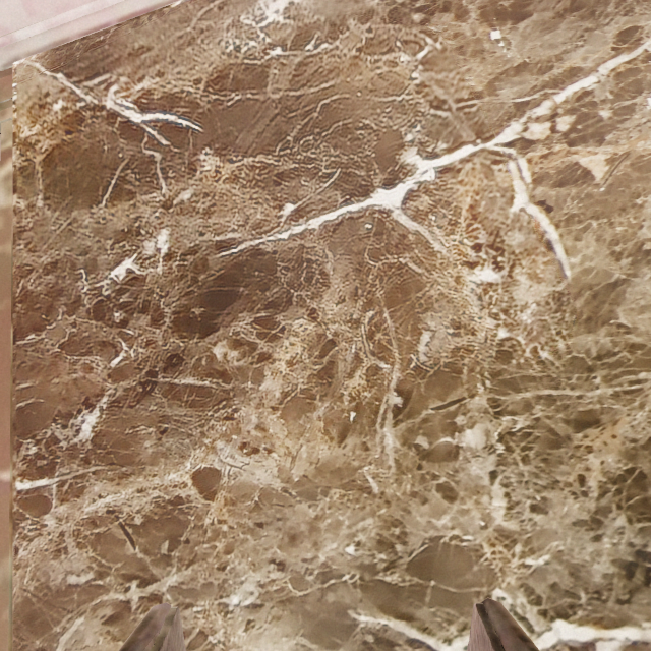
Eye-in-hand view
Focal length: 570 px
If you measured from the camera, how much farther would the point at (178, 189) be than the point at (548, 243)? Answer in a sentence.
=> Behind the point at (548, 243), at a greater camera distance, sits the point at (178, 189), by 0.062 m.
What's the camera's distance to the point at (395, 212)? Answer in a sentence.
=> From the viewpoint of this photo, the point at (395, 212) is 0.306 m away.
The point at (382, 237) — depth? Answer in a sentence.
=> The range from the camera to the point at (382, 237) is 0.303 m.
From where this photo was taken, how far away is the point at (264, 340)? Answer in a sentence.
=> The range from the camera to the point at (264, 340) is 0.302 m.
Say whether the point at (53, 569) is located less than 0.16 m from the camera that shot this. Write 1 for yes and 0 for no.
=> 0
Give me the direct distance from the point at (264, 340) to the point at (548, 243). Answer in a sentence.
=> The point at (264, 340) and the point at (548, 243) sit about 0.152 m from each other.
